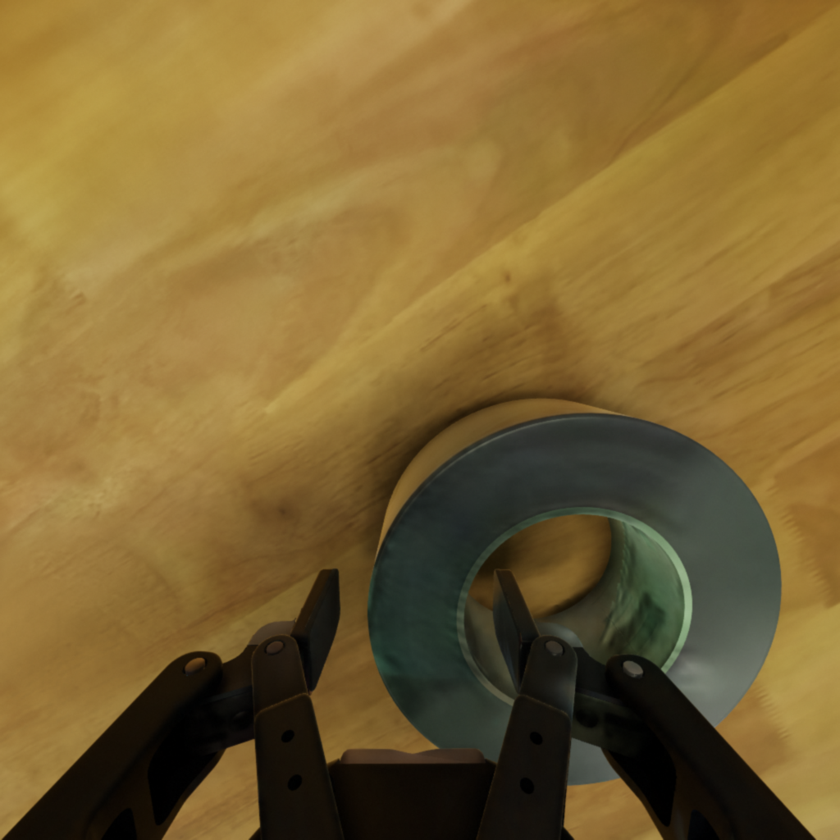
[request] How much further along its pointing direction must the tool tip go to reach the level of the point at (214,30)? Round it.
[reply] 2 cm
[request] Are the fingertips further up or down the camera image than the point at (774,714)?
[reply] up
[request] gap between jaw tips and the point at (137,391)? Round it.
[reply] 15 cm
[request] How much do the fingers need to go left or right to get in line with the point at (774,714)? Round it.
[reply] right 18 cm
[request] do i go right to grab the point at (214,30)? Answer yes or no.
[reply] no
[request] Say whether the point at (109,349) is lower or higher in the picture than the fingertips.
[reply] higher
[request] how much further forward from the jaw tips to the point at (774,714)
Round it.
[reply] 2 cm
